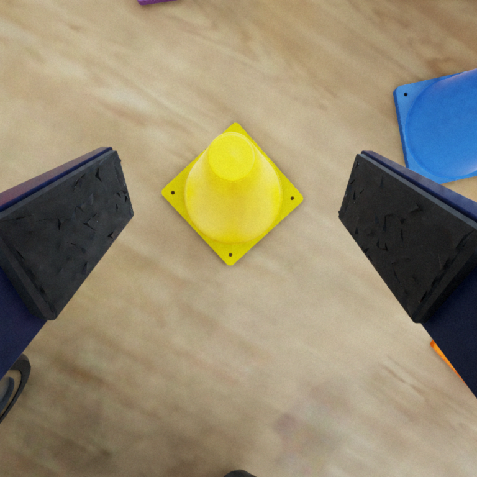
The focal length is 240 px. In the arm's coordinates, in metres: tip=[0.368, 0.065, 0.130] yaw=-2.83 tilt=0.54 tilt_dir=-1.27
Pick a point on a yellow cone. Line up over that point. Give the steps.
Yellow cone: at (235, 172)
Where the gripper would land: (235, 202)
Error right in the image ≈ 0.000 m
Error up in the image ≈ 0.013 m
Image right, in the arm's axes = (cos(yaw), sin(yaw)) = (cos(-2.83), sin(-2.83)) = (-0.952, -0.307)
Image up, in the arm's axes = (-sin(yaw), cos(yaw)) = (0.307, -0.952)
Move = error right * image right + error up * image up = 0.000 * (-0.952, -0.307) + 0.013 * (0.307, -0.952) = (0.004, -0.012) m
Goal = tip + move = (0.368, 0.065) + (0.004, -0.012) = (0.372, 0.053) m
Length of the move = sqrt(0.004^2 + (-0.012)^2) = 0.013 m
Lined up already (within 0.02 m)? 0.013 < 0.02, so yes
